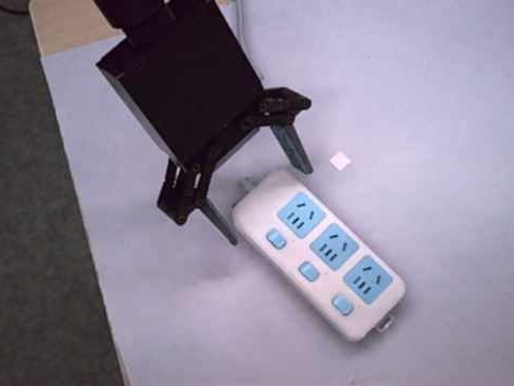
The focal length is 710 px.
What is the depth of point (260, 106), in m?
0.580
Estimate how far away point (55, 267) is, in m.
1.335
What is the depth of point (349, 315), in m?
0.622
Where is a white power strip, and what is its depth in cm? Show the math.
Position in the image: (359, 272)
Endpoints: (287, 280), (343, 223)
Span in pixels = √((343 - 287)² + (280 - 223)²) = 80 px
Physical span ≈ 7.3 cm
Distance = focal length · physical span / span in pixels = 710 · 7.3 / 80 = 64.8 cm
